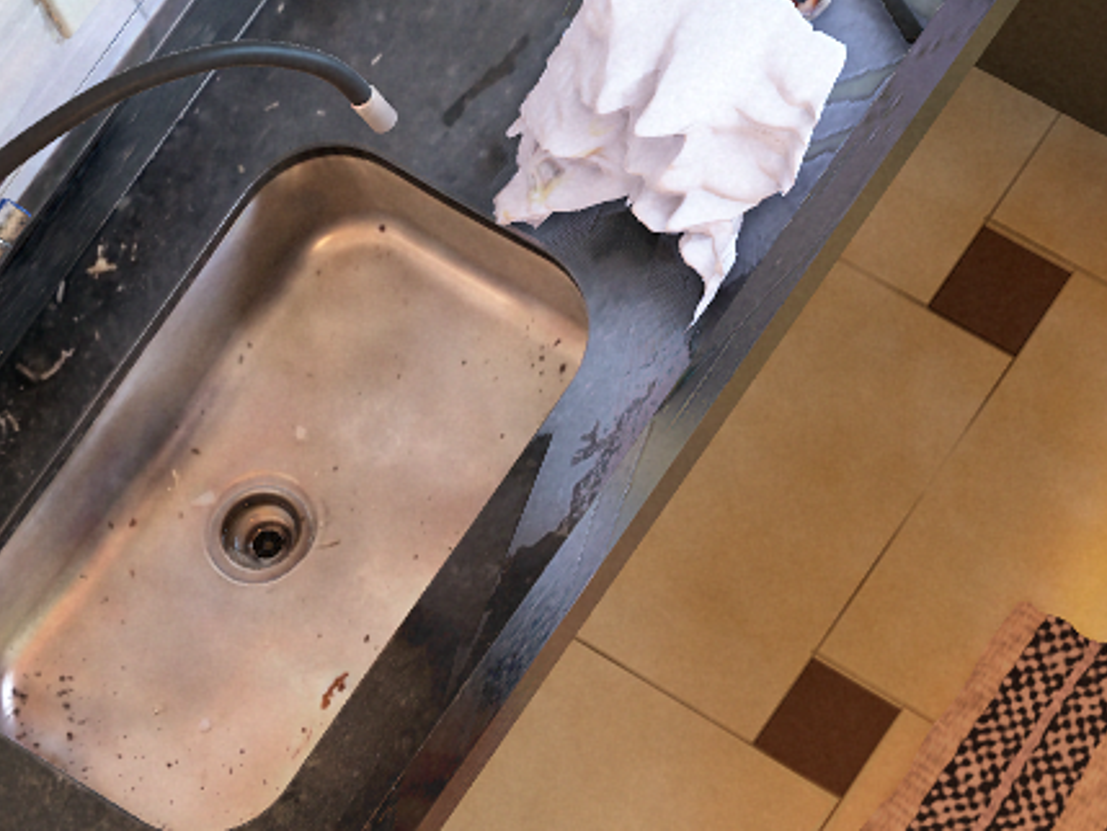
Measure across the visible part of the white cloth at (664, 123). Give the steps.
Actual size: about 23.5 cm
Endpoints: (549, 55), (784, 195)
Size in pixels = sqrt((784 - 549)^2 + (195 - 55)^2) = 274 px
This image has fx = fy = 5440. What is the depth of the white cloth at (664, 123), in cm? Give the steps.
Distance = focal length * actual size / size in pixels = 5440 * 23.5 / 274 = 466.6 cm
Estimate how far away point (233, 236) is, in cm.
452.1
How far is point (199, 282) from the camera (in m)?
4.509
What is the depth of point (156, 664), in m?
4.529
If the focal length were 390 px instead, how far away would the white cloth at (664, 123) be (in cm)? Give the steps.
Distance = focal length * actual size / size in pixels = 390 * 23.5 / 274 = 33.4 cm
